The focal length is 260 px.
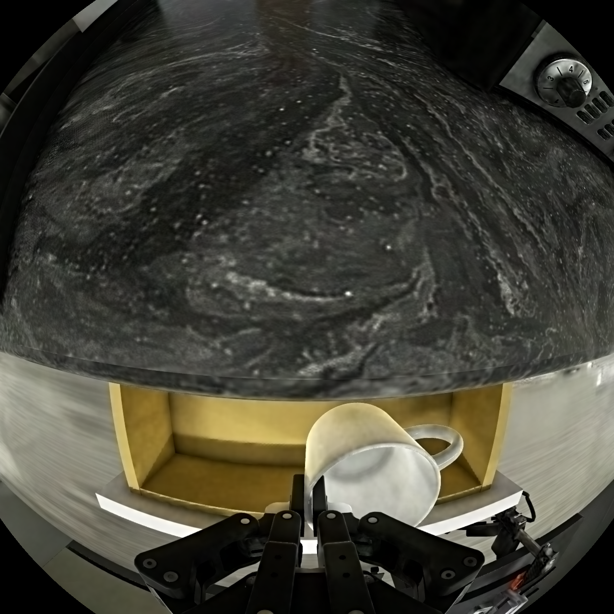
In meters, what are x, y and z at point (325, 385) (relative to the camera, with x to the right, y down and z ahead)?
(0.007, 0.029, 0.090)

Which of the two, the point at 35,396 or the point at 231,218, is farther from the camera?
the point at 35,396

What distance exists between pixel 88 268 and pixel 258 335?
0.305ft

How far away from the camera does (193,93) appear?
0.10 meters

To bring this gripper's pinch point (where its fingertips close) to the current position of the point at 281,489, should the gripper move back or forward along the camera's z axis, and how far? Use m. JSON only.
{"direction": "forward", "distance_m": 0.059}

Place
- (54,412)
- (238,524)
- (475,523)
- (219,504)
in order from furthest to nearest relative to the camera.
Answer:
(54,412), (475,523), (219,504), (238,524)

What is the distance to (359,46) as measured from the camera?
10.3 cm

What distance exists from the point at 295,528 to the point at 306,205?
0.13 m

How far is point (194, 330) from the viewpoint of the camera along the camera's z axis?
9.1 cm

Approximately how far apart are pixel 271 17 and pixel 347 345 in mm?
242

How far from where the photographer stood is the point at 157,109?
0.321ft

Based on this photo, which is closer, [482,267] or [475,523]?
[482,267]

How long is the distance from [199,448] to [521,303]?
30.4 centimetres

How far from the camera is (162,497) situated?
0.506 ft

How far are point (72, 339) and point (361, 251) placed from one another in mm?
142

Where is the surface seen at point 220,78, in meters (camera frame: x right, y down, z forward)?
(-0.049, -0.130, 0.099)

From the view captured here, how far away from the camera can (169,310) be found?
0.09 meters

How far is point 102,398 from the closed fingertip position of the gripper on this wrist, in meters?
1.33

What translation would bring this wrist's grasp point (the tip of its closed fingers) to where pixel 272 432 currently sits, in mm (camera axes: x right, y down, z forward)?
(-36, 16, 105)

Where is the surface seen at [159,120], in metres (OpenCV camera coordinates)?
(-0.081, -0.102, 0.097)

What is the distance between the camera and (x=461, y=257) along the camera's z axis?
94mm

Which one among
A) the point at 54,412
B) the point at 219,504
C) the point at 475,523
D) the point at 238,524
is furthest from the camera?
the point at 54,412

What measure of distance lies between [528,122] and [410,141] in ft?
0.42

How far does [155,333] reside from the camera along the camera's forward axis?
9.1cm

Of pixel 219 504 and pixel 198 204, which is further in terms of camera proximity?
pixel 219 504

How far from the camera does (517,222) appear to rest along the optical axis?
96mm

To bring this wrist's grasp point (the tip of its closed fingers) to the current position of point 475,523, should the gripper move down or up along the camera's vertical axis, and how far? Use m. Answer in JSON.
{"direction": "down", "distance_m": 0.267}
